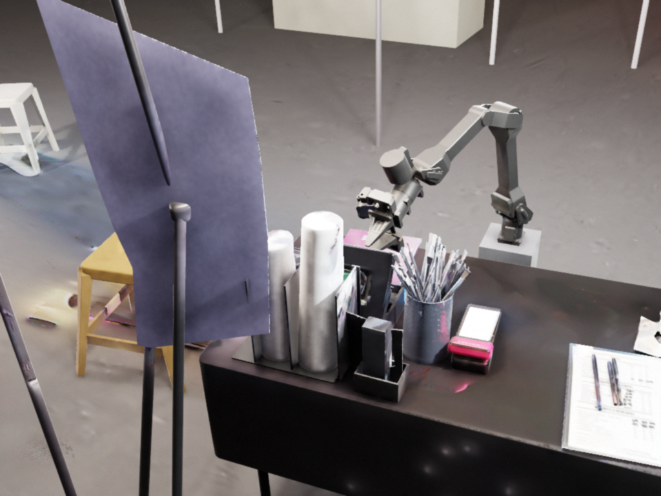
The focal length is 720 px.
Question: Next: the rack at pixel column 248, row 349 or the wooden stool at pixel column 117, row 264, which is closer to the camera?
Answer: the rack

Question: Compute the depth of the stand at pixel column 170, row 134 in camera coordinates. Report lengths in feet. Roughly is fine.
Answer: 5 feet

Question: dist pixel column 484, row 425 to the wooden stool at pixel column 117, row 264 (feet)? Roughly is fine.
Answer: 5 feet

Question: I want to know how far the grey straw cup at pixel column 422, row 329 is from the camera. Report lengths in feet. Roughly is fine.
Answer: 5 feet

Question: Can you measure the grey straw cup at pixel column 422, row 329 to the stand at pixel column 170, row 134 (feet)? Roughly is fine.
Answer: 2 feet

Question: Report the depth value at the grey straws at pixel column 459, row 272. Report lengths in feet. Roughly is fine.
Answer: 5 feet

